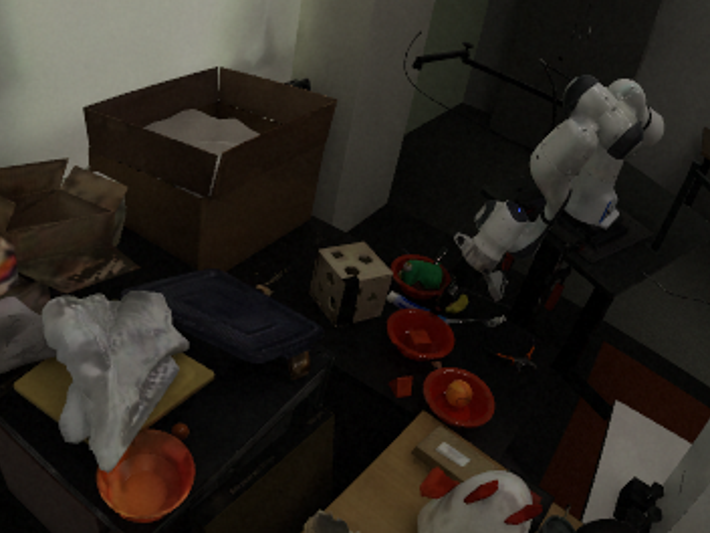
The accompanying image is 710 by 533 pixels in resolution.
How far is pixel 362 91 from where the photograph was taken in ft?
8.76

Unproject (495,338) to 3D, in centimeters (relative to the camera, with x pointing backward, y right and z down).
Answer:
(-166.9, 38.3, 18.6)

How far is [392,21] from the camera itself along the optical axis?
260.7 cm

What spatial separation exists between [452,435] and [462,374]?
0.689 feet

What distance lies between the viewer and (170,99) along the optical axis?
1755 mm

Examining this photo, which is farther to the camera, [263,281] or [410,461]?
[263,281]

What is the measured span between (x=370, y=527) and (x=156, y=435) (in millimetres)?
436

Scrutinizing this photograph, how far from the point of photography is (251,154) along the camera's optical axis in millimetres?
1462

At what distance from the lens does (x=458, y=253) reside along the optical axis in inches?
130.90

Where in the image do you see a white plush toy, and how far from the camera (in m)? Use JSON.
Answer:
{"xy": [460, 531], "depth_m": 0.992}

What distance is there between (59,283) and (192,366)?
12.41 inches

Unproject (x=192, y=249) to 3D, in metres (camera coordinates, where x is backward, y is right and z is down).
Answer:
(-1.506, -0.397, -0.046)

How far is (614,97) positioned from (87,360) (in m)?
1.25

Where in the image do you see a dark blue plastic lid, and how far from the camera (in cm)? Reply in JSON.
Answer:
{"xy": [232, 309], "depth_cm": 133.2}

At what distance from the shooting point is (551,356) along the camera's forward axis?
1662mm

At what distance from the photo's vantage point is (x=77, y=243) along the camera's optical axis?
1205mm

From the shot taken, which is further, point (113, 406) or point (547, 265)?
point (547, 265)

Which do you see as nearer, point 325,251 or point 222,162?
point 222,162

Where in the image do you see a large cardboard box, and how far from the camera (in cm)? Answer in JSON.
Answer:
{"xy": [247, 190], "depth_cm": 155.5}

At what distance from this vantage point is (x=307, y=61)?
2.69m
